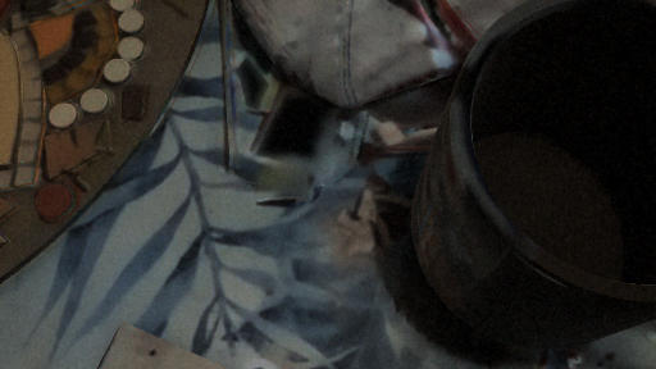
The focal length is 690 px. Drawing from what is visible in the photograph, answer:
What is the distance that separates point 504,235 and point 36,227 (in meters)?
0.225

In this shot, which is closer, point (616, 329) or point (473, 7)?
point (616, 329)

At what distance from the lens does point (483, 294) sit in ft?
0.855

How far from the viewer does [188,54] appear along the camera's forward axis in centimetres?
36.3

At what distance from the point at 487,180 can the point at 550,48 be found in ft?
0.274

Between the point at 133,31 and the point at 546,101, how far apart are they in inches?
8.33

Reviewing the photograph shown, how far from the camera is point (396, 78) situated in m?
0.346

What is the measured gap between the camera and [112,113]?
35.0 centimetres

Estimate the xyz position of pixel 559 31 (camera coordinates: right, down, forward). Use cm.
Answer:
(8.6, -5.7, 25.7)

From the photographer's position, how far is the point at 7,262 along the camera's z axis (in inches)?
12.68

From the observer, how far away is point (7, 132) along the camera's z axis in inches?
13.48

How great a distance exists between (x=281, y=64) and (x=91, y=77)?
0.097 m

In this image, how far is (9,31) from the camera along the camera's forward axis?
0.368 m

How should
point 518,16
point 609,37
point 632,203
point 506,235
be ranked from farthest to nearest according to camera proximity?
point 632,203 → point 609,37 → point 518,16 → point 506,235

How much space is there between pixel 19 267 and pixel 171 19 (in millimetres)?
148

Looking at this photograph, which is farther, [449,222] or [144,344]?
[144,344]

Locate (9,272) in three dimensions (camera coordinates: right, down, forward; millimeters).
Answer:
(-148, 41, 321)

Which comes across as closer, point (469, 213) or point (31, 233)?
point (469, 213)

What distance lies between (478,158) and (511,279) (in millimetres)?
118

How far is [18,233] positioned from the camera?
1.073 ft

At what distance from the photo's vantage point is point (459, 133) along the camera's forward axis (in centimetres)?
22.2

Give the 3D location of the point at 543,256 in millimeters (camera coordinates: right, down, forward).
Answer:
(65, 22, 208)

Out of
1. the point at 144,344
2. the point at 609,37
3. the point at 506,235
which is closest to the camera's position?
the point at 506,235
